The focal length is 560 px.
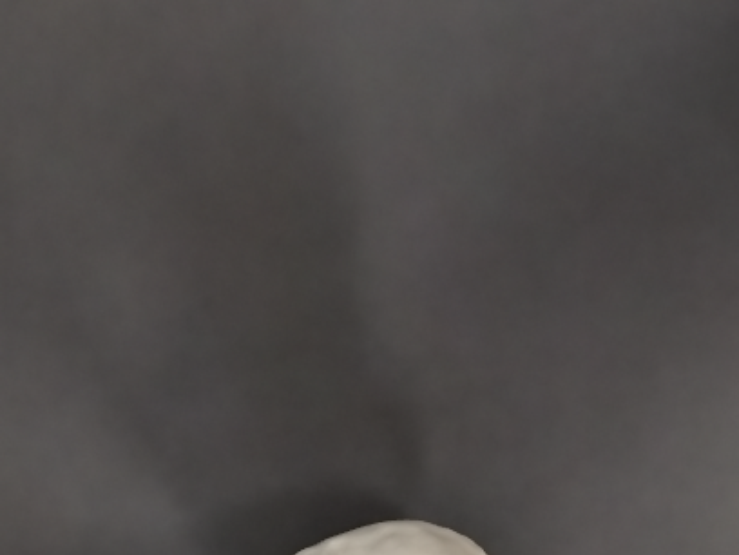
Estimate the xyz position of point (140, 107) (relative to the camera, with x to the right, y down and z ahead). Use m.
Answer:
(-0.044, -0.033, 0.099)

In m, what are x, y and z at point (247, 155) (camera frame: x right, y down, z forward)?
(-0.022, -0.023, 0.099)

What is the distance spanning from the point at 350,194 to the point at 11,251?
74 mm

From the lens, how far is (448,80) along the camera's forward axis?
0.313 ft

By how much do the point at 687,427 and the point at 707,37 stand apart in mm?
82

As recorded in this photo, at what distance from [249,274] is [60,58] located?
6.1cm

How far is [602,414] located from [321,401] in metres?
0.057

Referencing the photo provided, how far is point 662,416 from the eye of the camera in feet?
0.338

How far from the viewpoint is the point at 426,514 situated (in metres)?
0.109

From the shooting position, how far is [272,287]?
103 millimetres

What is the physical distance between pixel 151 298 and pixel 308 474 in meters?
0.048

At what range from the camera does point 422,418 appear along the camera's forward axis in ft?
0.346

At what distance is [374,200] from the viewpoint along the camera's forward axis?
99mm

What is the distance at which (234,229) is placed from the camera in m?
0.101

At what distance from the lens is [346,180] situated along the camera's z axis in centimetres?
9.9

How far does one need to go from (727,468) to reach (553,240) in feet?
0.228

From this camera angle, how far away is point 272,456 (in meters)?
0.108

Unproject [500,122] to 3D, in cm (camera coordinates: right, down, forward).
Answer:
(2.3, -2.8, 9.6)
